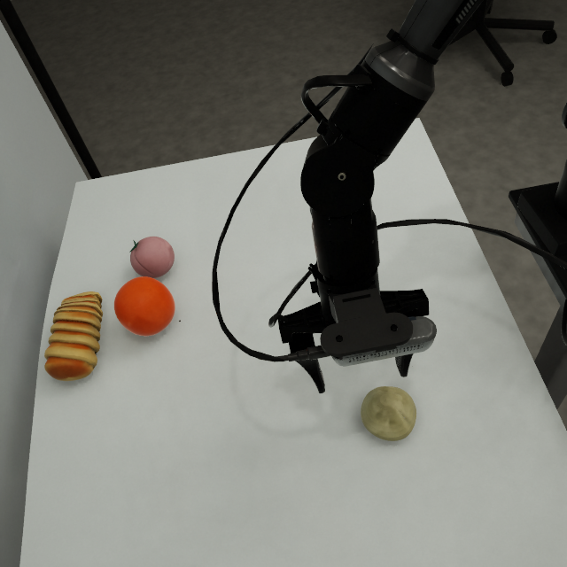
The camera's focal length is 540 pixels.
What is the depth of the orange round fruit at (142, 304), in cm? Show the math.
Real size ≈ 7.7 cm
Edges: (123, 285), (166, 327)
Size in the image = √((166 - 123)² + (327 - 285)²) = 60 px
Distance from the camera = focal length · real size / size in the image = 540 · 7.7 / 60 = 69.3 cm
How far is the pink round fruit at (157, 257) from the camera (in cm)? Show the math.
Real size ≈ 6.1 cm
Edges: (130, 257), (174, 257)
Size in the image = 174 - 130 = 44 px
Distance from the camera = focal length · real size / size in the image = 540 · 6.1 / 44 = 74.9 cm
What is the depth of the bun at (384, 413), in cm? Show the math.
Real size ≈ 6.0 cm
Edges: (360, 413), (416, 413)
Size in the image = 416 - 360 = 56 px
Distance from the camera = focal length · real size / size in the image = 540 · 6.0 / 56 = 57.9 cm
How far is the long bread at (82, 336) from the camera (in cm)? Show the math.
Real size ≈ 5.9 cm
Edges: (52, 334), (99, 338)
Size in the image = √((99 - 52)² + (338 - 334)²) = 47 px
Distance from the camera = focal length · real size / size in the image = 540 · 5.9 / 47 = 67.8 cm
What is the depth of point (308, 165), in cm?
42.1
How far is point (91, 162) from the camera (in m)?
1.339
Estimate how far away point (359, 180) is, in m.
0.421
